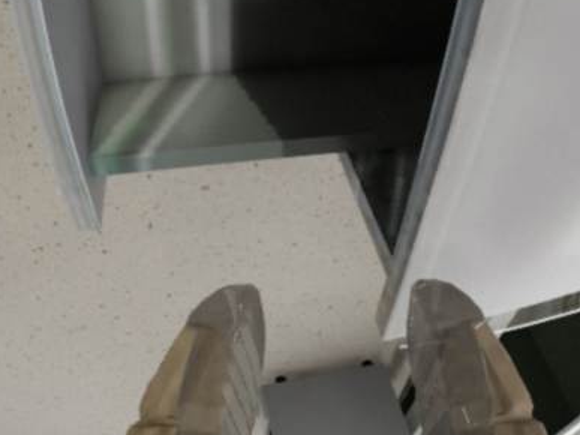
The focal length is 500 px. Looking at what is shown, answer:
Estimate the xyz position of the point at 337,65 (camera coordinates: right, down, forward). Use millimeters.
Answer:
(40, -130, 410)

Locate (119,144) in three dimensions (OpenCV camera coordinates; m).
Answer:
(-0.118, -0.048, 0.326)

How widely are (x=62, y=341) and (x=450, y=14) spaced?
1.845 m

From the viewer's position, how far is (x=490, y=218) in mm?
222

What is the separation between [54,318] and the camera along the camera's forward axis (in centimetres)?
165.5

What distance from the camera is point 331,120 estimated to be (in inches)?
13.89

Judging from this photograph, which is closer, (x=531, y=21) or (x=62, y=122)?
(x=531, y=21)

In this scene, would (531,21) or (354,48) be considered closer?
(531,21)

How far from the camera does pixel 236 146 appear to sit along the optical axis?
33.1 centimetres

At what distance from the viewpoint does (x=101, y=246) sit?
4.694 ft

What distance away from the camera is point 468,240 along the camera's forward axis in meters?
0.231

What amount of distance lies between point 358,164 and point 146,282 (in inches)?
53.54

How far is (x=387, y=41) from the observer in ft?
1.314

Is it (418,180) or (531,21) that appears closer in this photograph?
(531,21)

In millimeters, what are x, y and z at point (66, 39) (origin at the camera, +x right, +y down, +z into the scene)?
(-138, -103, 267)

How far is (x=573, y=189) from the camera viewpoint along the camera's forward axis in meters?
0.221

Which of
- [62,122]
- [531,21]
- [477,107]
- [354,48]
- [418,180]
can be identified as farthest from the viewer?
[354,48]

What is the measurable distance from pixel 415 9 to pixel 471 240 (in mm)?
240

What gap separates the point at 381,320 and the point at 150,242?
1.263 m

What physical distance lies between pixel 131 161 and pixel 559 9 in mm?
272

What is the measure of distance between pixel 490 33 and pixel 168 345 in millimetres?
1933

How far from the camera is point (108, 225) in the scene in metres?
1.374

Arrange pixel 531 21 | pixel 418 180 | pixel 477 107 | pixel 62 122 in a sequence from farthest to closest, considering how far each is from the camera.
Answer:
pixel 62 122
pixel 418 180
pixel 477 107
pixel 531 21
